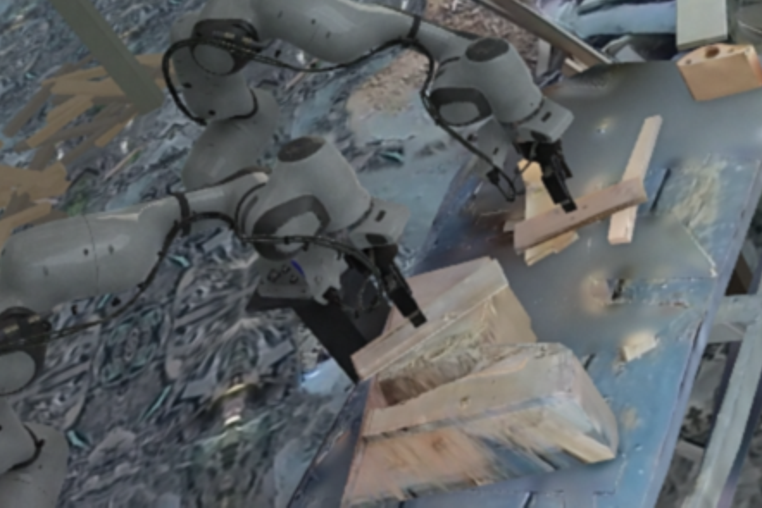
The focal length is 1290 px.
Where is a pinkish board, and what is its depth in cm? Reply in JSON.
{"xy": [599, 202], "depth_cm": 229.2}
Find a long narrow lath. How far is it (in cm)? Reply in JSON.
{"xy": [642, 148], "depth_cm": 237.3}
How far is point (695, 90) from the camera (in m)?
2.412
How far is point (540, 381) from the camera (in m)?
1.822
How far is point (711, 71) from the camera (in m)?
2.370
